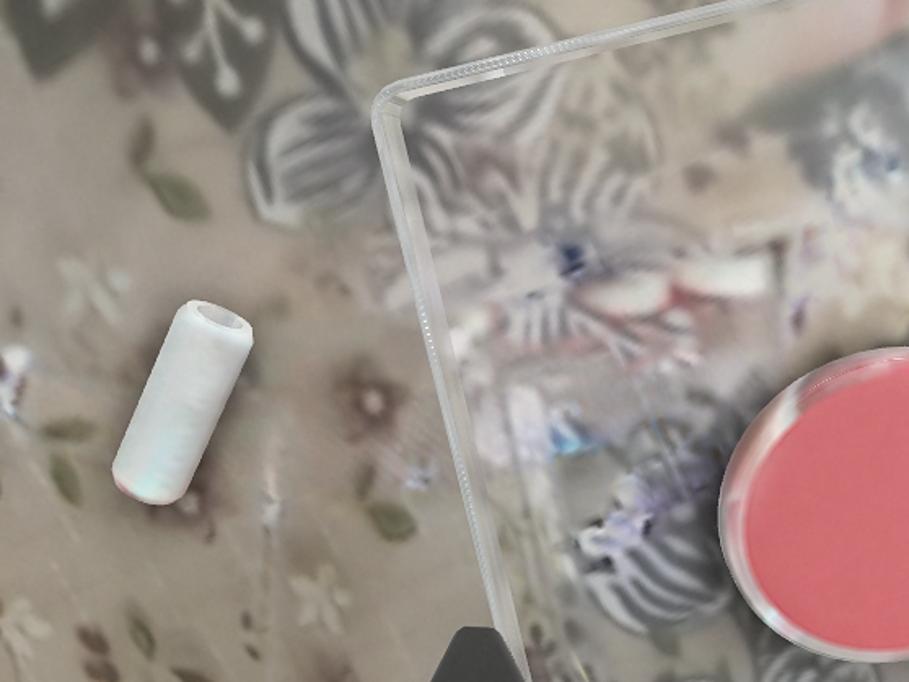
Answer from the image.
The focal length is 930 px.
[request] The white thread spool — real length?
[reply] Around 2.9 centimeters
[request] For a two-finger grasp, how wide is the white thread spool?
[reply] Around 1.0 centimeters
